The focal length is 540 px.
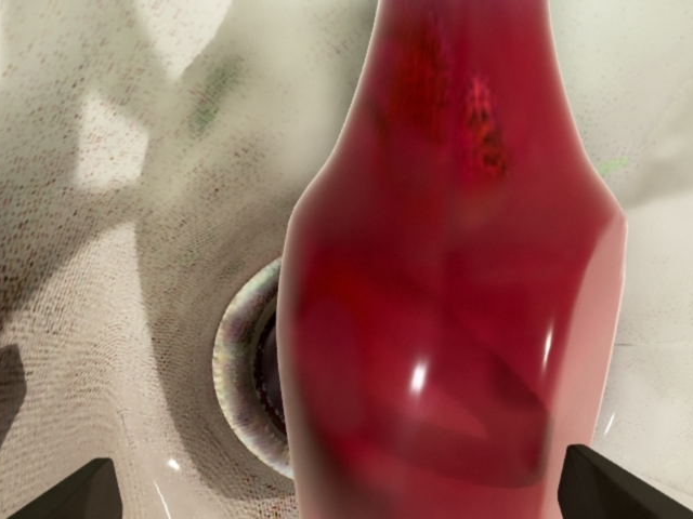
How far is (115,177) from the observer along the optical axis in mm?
122

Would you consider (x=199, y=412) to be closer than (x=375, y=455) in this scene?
No

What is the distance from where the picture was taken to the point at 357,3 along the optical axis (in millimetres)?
115

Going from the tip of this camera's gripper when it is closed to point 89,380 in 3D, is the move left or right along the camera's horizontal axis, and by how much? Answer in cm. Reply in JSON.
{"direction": "left", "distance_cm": 6.8}

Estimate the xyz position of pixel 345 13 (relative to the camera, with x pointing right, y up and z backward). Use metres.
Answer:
(0.000, 0.053, -0.116)

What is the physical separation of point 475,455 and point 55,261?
0.095 metres

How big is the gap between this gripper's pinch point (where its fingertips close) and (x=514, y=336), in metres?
0.042

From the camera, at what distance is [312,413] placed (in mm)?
115

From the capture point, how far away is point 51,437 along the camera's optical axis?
0.131m

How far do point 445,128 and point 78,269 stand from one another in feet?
0.295

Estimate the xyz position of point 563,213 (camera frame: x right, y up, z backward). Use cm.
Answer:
(3.7, 0.8, -9.1)

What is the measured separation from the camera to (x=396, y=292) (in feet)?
0.304

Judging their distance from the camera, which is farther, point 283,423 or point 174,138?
point 283,423

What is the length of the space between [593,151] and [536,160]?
5.6 centimetres

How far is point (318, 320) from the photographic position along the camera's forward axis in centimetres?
10.4

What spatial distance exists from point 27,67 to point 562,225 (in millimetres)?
87

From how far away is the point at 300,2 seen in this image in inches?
4.44

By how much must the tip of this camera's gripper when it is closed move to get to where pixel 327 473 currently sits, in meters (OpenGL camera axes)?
(-0.004, -0.006, -0.017)

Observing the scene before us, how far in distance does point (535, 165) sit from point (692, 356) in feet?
0.373

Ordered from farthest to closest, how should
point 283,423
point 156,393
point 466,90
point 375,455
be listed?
point 283,423 > point 156,393 > point 375,455 > point 466,90

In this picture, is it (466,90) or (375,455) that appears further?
(375,455)

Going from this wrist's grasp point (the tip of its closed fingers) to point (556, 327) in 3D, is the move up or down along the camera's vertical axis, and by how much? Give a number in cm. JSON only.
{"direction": "up", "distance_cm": 3.0}

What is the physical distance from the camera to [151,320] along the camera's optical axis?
15.8 centimetres

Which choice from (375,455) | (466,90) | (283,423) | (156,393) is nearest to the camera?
(466,90)

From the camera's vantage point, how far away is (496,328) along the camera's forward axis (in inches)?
3.58

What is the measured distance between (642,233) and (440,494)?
9.1 centimetres

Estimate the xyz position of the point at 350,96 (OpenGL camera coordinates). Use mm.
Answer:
(1, 38, -128)
